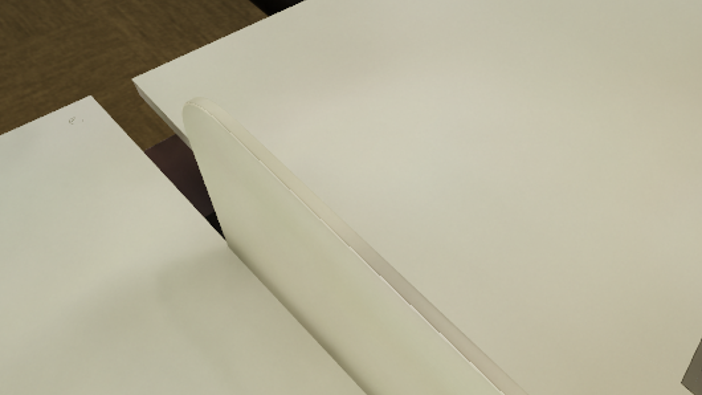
Q: I want to know how far point x=323, y=157 is from the white desk divider seen at x=384, y=361.
A: 26.3 cm
Q: Please report the distance between the lens and point x=590, y=175.
A: 46.1 cm
Q: Quick one: depth of the white desk divider seen at x=384, y=361?
A: 23.1 cm
Q: Where along the depth axis is point x=323, y=157, counting from the camera?
A: 44.9 cm
